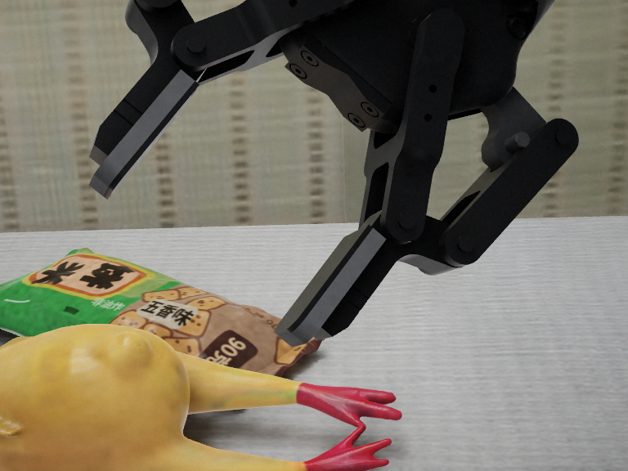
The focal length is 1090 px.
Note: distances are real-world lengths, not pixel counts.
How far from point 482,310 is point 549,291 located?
1.88 inches

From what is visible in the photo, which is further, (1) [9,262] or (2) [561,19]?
(2) [561,19]

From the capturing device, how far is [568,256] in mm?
695

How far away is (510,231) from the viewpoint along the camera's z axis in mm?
735

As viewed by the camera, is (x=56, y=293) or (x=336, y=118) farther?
(x=336, y=118)

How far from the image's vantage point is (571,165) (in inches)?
38.75

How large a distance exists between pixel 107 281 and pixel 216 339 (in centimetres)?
8.5

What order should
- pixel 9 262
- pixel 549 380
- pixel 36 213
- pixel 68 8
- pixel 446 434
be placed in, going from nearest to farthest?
pixel 446 434 → pixel 549 380 → pixel 9 262 → pixel 68 8 → pixel 36 213

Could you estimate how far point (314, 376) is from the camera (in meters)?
0.568

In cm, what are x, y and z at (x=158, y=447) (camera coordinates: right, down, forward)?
(-6.7, 9.1, 46.5)

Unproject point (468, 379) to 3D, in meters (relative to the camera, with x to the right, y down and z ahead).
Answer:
(0.080, 0.074, 0.562)

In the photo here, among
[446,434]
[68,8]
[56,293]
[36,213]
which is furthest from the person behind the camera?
[36,213]

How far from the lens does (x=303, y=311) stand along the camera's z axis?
0.975 ft

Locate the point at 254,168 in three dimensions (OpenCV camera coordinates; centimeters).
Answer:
(-5.1, -5.8, 92.8)

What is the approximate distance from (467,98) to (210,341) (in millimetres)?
273

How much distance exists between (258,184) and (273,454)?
1.484 ft

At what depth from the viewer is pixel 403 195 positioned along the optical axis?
0.311 m

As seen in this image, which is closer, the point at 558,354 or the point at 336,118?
the point at 558,354

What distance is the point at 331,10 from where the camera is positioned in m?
0.308

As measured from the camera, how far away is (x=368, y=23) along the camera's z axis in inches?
12.50

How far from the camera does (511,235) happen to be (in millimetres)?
729

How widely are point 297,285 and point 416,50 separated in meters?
0.363

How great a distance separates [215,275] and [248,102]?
261mm
